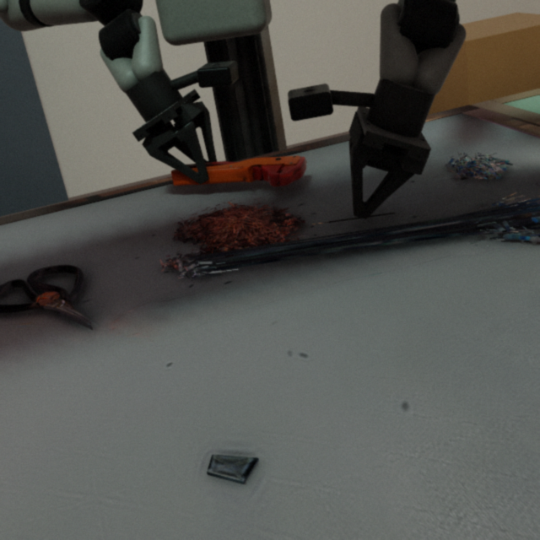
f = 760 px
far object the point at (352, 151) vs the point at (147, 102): the point at (147, 102)
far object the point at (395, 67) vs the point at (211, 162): the point at (211, 162)
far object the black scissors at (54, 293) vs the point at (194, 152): the point at (194, 152)
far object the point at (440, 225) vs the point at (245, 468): the point at (440, 225)
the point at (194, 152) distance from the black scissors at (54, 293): 291 millimetres
